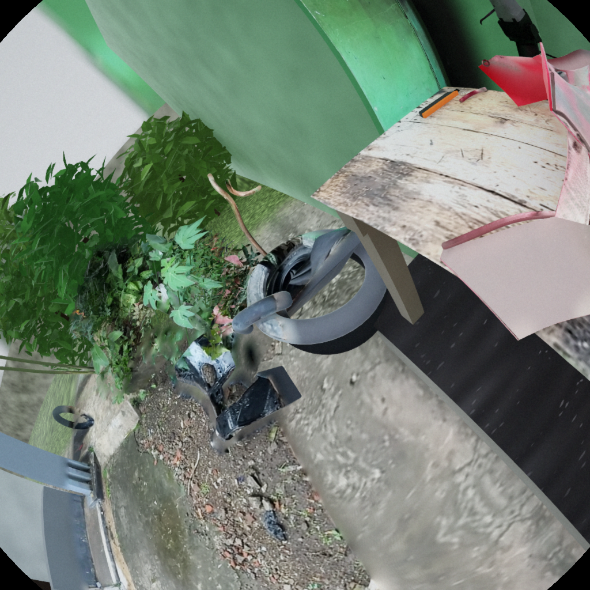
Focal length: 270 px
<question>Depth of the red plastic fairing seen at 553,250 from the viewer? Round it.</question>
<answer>12 centimetres.</answer>
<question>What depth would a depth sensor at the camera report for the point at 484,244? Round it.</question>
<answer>16 centimetres.</answer>
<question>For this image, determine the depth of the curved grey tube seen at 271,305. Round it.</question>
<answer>72 centimetres.</answer>
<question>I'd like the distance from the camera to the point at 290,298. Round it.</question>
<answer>72 centimetres.</answer>
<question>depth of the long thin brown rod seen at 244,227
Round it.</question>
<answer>98 centimetres.</answer>
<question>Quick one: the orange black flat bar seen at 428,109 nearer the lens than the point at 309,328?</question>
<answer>Yes.</answer>
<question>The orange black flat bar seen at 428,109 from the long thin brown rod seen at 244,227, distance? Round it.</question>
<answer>75 centimetres.</answer>
